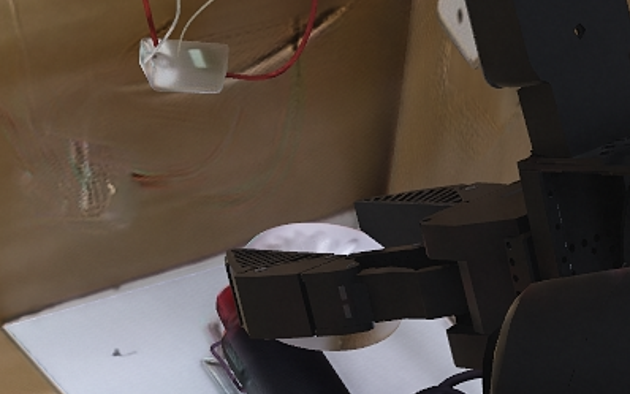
Next, the distance between the spot at [298, 301] and the spot at [431, 217]. Give it in centimeters. Answer in JSON.
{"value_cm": 7}

What's the camera depth reading for the spot at [477, 222] in centimeters? Answer in JSON.
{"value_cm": 172}

Distance, the spot at [629, 89] to the spot at [618, 170] in centimeters? Answer in JSON.
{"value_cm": 5}

How far is the spot at [421, 277] from me, looking through this camera in centimeters? Answer in JSON.
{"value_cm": 175}

How far would I have to move to get from the spot at [477, 222] to the spot at [421, 277] in a straight line in centimeters? Answer in JSON.
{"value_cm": 4}

